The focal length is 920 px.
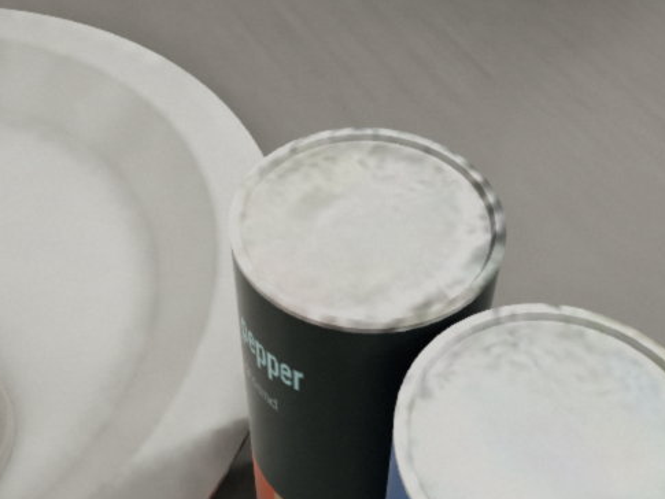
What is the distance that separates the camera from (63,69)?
27.5cm

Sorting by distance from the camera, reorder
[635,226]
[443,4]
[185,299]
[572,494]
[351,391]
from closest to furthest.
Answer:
[572,494] < [351,391] < [185,299] < [635,226] < [443,4]

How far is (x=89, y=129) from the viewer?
269 mm

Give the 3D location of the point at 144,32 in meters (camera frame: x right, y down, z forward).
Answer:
(-0.064, -0.074, 0.315)

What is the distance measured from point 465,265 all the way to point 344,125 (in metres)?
0.160

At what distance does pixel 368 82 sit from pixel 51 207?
10.7 cm

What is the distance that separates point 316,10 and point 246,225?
0.682ft

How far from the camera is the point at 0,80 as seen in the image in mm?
280

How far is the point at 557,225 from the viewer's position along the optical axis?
0.840 feet

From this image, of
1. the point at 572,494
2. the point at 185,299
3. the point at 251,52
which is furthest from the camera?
the point at 251,52

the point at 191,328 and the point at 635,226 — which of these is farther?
the point at 635,226

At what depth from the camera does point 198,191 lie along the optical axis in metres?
0.241

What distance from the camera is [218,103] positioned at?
263 millimetres

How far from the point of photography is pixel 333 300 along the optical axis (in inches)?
4.92

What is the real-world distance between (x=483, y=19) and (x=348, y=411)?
22.0 centimetres

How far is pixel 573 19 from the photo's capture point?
0.324 meters

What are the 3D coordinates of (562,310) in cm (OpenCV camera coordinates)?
(3.1, 0.8, 12.3)

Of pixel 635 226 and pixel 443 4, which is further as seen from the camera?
pixel 443 4

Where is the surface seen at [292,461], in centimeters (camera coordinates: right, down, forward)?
(-0.7, 3.5, 15.3)

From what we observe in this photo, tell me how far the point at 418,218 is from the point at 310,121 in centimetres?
15.5

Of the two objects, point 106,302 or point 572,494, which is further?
point 106,302

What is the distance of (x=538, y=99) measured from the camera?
293 millimetres

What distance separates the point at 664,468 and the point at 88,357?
149 millimetres
